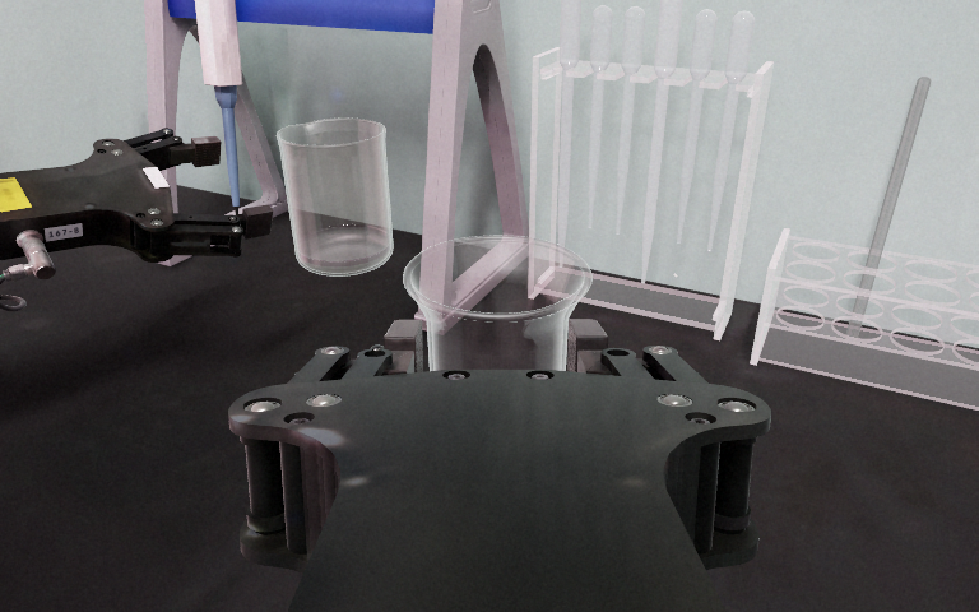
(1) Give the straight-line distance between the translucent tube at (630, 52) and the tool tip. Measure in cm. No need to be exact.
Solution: roughly 36 cm
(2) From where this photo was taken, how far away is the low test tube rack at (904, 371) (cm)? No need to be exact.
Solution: roughly 48 cm
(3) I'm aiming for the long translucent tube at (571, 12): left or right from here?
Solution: right
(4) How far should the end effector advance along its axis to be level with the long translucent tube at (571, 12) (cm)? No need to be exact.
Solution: roughly 34 cm
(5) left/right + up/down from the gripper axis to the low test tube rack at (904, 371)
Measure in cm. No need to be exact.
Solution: right 27 cm and down 10 cm
